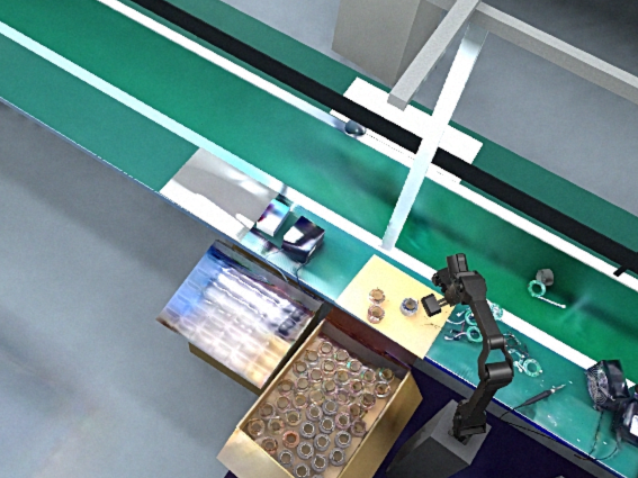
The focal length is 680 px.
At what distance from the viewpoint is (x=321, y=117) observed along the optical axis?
2.582m

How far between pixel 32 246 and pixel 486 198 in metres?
1.953

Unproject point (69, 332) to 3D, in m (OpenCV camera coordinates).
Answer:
(-1.046, 0.391, 2.810)

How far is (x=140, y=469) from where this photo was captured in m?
2.591

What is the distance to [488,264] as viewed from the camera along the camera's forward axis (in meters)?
2.370

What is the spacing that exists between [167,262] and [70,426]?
79.3cm

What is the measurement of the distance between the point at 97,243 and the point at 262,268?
3.176 feet

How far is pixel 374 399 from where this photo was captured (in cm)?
232.6

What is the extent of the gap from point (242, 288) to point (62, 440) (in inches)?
37.86

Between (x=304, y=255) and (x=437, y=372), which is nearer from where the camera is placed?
(x=304, y=255)

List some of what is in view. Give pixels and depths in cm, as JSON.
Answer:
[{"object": "black fume fan", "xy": [608, 387], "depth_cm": 207.8}, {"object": "plastic tray", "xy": [240, 314], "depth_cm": 235.7}]

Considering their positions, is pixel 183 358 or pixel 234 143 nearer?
pixel 234 143

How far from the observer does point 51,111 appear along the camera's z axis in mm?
2455

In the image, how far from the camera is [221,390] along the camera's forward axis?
277.0 centimetres

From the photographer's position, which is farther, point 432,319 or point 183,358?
point 183,358

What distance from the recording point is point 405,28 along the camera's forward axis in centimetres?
330.0

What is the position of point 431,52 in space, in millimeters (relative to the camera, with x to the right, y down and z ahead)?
(215, -356, 1297)

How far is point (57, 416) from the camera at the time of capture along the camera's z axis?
8.681ft
